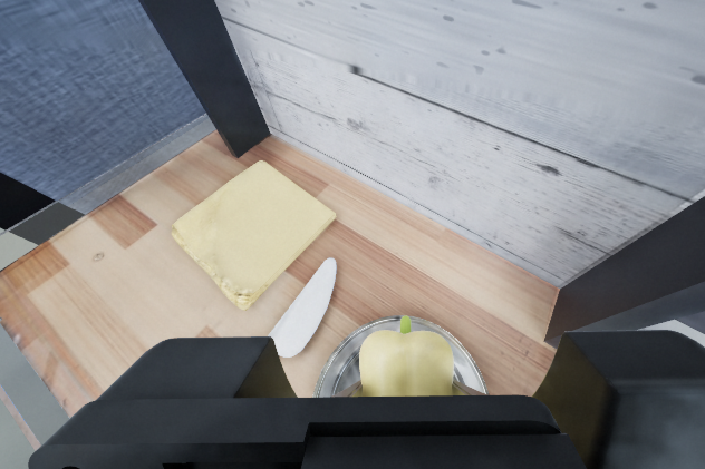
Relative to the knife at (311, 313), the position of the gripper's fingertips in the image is lower.
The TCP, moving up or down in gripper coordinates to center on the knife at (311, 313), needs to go 1.2 cm down.
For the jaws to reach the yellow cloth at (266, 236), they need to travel 11.5 cm to the left, 2.5 cm up and 11.7 cm forward.
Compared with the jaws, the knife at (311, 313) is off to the left.
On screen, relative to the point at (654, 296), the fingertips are lower.
